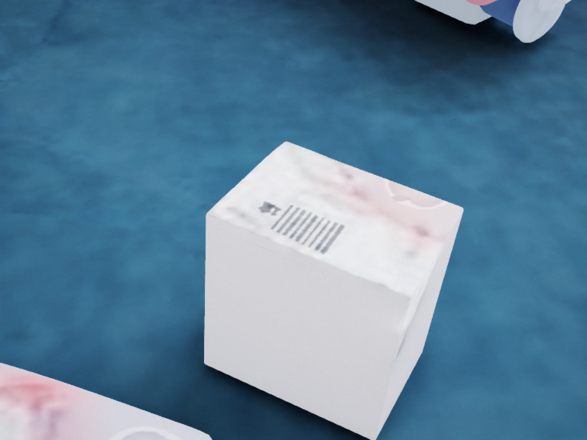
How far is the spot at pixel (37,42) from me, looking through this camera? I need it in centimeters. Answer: Approximately 43.1 cm.
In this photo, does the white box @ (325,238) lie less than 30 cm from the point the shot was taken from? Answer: Yes.
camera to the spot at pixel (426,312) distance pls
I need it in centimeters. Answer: Approximately 25.7 cm.
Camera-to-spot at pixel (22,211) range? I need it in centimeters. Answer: Approximately 32.8 cm.
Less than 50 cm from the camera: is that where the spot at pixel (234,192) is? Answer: Yes.
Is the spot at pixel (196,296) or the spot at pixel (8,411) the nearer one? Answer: The spot at pixel (8,411).
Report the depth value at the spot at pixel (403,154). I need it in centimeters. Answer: Approximately 38.2 cm.
